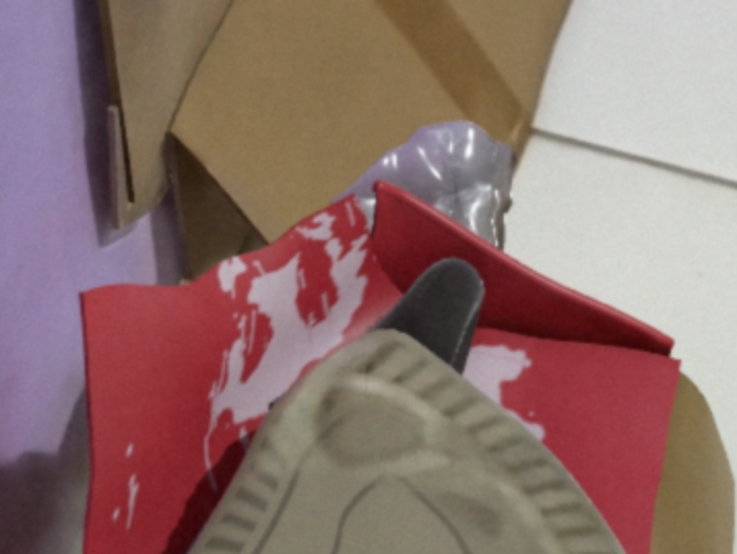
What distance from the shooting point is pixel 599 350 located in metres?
2.134

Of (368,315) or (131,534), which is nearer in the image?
(131,534)

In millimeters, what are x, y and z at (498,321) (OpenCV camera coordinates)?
(67, 23, 2143)

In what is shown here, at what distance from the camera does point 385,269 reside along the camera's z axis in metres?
2.130

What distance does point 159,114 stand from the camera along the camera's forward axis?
7.220ft

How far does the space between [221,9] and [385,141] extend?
0.482ft

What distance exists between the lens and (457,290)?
2080 millimetres

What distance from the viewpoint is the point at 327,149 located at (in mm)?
2313

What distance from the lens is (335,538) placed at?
6.313 feet

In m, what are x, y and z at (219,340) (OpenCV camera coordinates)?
(-0.073, 0.031, 2.038)

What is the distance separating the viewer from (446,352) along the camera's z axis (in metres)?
2.044

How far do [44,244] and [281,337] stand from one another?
0.450 feet

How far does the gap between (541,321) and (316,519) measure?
0.250 meters

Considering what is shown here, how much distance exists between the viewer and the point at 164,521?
79.24 inches

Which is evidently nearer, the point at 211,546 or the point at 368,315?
the point at 211,546

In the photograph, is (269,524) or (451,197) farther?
(451,197)

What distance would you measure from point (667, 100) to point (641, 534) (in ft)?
1.616

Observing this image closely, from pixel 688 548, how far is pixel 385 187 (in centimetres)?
24.1

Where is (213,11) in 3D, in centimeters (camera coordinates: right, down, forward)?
(-8.3, -14.3, 224.9)

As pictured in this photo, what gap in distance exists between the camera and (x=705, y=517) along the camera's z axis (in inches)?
84.56

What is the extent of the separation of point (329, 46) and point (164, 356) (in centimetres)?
37.2
